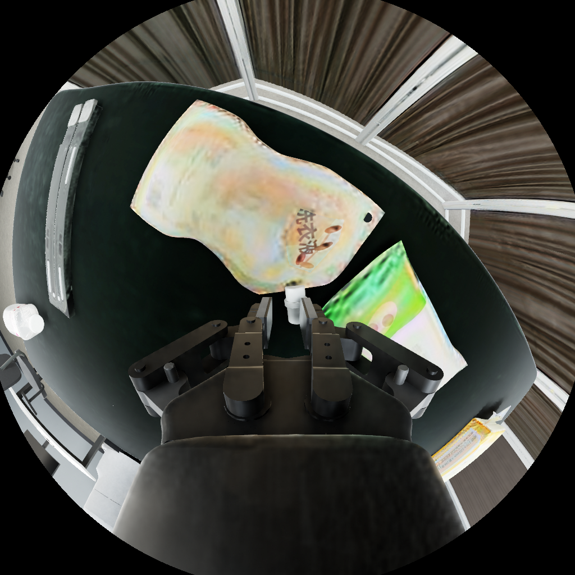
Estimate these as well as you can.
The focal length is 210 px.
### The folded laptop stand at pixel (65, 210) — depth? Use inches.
5

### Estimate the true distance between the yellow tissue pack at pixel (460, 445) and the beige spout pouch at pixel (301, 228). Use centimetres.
53

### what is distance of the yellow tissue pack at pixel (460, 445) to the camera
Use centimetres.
24

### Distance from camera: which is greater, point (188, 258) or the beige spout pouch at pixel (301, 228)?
point (188, 258)

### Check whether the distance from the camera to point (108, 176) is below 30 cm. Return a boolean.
true

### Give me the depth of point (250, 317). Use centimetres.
11

